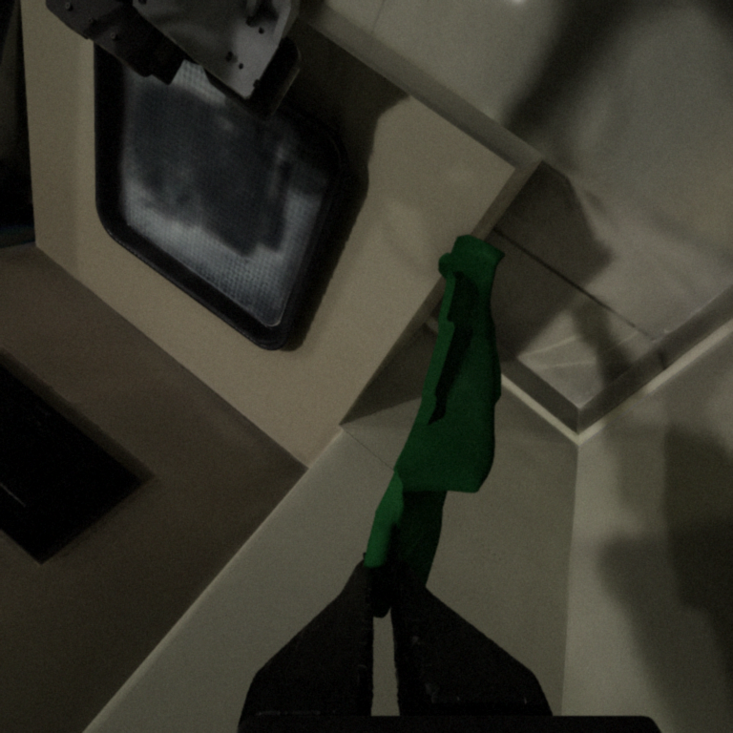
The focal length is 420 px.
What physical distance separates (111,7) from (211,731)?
16.03 inches

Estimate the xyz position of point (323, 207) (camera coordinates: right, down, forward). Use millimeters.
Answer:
(-35, -126, 333)

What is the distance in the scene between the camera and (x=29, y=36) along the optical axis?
39.7 cm

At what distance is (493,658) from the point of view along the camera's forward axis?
8.3 centimetres

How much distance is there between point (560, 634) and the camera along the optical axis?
1.337 ft

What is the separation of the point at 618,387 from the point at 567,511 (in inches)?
8.81

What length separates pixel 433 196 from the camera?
29.9cm

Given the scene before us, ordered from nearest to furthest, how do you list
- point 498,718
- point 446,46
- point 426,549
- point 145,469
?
point 498,718, point 426,549, point 145,469, point 446,46

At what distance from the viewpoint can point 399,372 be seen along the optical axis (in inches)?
22.06

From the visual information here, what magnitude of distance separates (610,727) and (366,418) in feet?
1.342

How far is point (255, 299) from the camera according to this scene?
1.354 ft

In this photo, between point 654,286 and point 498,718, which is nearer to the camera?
point 498,718

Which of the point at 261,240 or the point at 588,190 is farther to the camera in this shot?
the point at 588,190

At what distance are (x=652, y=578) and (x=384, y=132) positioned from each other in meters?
0.428

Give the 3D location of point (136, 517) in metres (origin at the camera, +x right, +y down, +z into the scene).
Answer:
(-0.211, 0.139, 0.385)

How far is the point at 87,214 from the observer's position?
1.557 ft

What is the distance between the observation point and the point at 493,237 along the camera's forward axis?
2.146ft
